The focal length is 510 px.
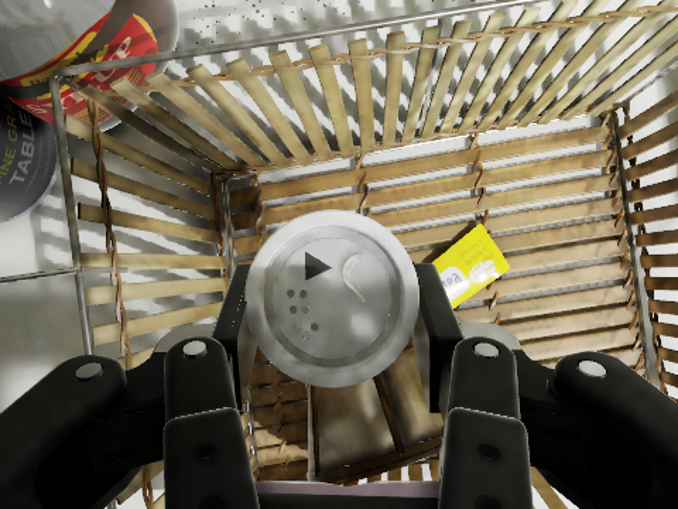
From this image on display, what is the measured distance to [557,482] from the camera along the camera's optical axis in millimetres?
102

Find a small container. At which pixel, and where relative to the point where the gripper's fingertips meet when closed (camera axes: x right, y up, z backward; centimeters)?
[351,318], offset (0.5, -0.5, 2.5)

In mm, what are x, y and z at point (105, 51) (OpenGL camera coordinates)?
(-110, 95, -237)

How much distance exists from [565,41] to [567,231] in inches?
4.35

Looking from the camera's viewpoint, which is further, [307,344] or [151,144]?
[151,144]

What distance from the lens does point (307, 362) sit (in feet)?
0.41

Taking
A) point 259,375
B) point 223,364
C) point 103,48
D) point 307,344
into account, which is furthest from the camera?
point 259,375

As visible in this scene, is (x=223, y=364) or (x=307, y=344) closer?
(x=223, y=364)

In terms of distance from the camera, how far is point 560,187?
0.31 metres

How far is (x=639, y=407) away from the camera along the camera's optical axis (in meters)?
0.09

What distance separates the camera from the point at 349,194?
0.994ft

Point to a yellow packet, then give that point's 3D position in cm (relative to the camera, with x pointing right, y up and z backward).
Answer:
(459, 282), at (6.9, -1.6, -29.5)

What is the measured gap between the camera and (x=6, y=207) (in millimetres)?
278

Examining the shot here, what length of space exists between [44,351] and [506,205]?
28.8cm

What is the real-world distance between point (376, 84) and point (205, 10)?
0.11 m

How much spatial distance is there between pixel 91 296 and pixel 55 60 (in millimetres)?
104

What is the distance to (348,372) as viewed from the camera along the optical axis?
4.74 inches

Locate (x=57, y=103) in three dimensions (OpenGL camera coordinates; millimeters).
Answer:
(-116, 62, -207)

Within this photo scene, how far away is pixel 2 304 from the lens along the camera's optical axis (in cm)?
30.1
